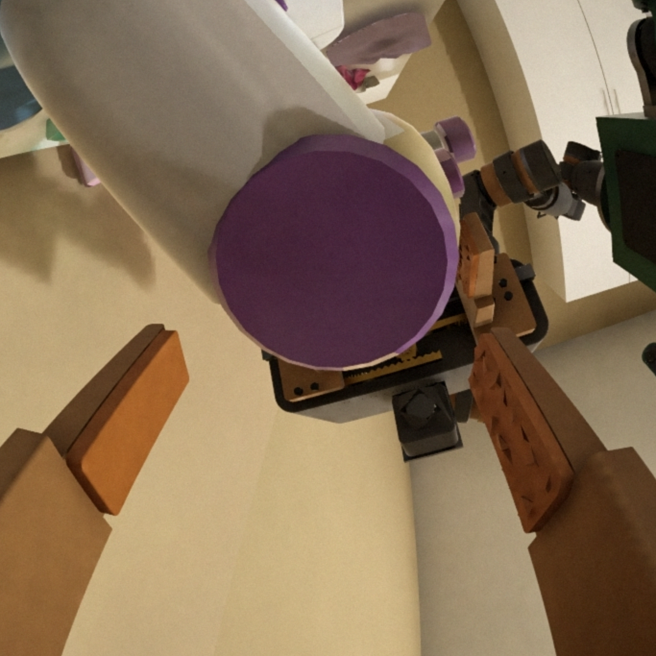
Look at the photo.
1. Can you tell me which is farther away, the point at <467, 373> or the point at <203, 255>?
The point at <467, 373>.
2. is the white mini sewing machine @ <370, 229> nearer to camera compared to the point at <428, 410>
Yep.
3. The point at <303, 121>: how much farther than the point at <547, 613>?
Approx. 2.4 cm.
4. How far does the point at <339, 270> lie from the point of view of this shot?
Approx. 6.3 cm.
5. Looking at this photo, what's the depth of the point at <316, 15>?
Approx. 13.2 cm.
